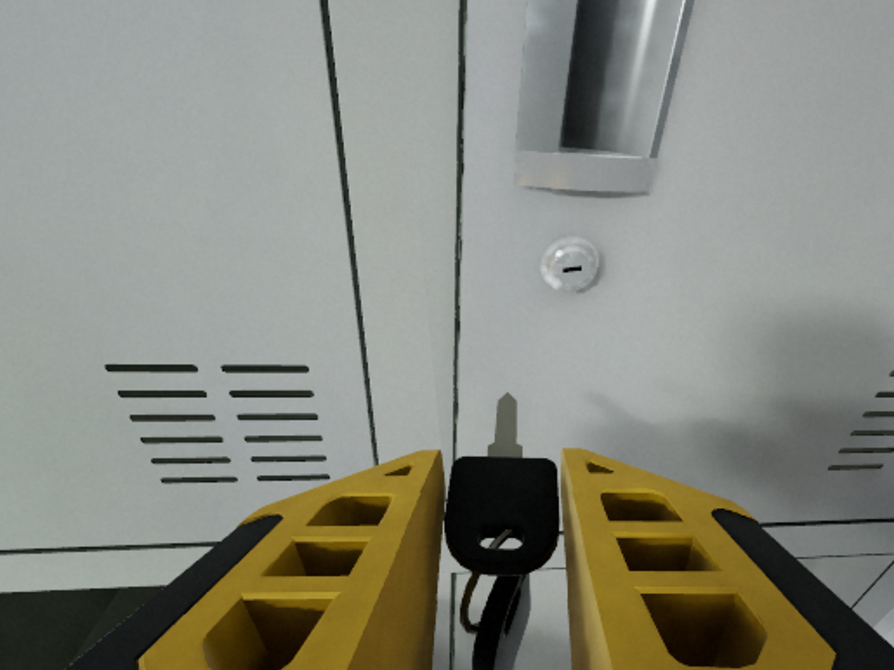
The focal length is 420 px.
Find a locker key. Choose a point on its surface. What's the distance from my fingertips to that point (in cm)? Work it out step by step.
Where the fingertips would meet: at (502, 463), depth ≈ 9.4 cm
Locker key: at (481, 488), depth ≈ 8.5 cm
Ahead = object depth - fingertip depth = 8.5 - 9.4 = -0.9 cm
Right of the fingertips ≈ -0.4 cm
Down from the fingertips ≈ 0.2 cm
Straight-line distance = sqrt(ahead^2 + right^2 + down^2) = sqrt((-0.9)^2 + (-0.4)^2 + 0.2^2) = 1.0 cm
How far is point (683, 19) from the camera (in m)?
0.104
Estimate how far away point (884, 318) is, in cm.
15.8
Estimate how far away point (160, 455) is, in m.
0.163
